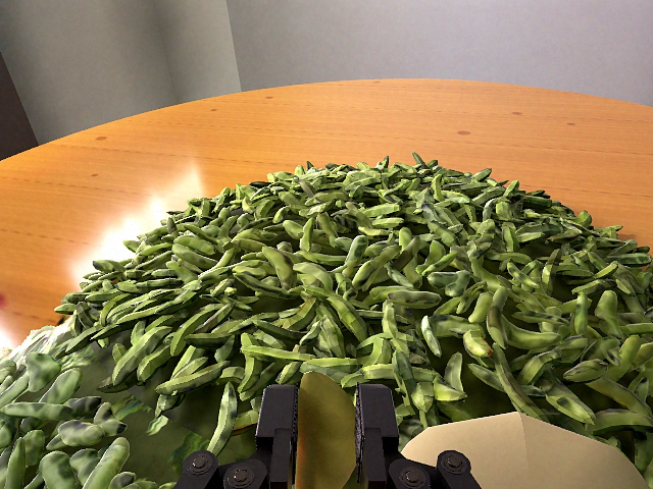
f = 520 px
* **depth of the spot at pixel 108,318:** 43.5 centimetres
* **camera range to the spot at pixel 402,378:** 32.9 centimetres
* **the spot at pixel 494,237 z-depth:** 44.9 centimetres
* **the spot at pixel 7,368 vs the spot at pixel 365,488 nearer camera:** the spot at pixel 365,488
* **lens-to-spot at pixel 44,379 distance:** 35.6 centimetres
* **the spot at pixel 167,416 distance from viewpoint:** 36.5 centimetres
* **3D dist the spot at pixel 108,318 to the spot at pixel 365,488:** 37.3 centimetres
